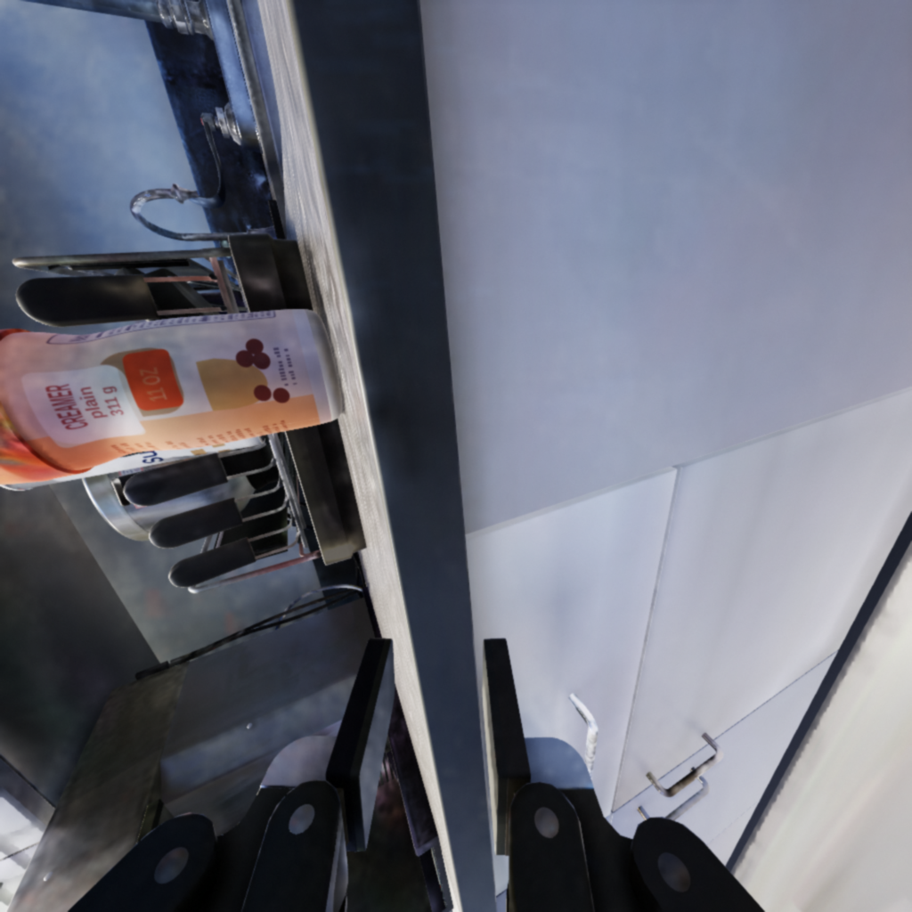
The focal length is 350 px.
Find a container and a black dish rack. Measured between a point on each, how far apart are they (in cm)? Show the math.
Container: pixel (178, 363), depth: about 17.1 cm
Black dish rack: pixel (313, 461), depth: about 31.2 cm
Gap in the image plane: about 5.1 cm
Depth gap = 31.2 - 17.1 = 14.1 cm
Total distance = sqrt(gap in the image plane^2 + depth gap^2) = sqrt(5.1^2 + 14.1^2) = 15.0 cm
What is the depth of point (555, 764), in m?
0.072
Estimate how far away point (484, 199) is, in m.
0.138
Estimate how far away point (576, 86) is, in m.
0.137
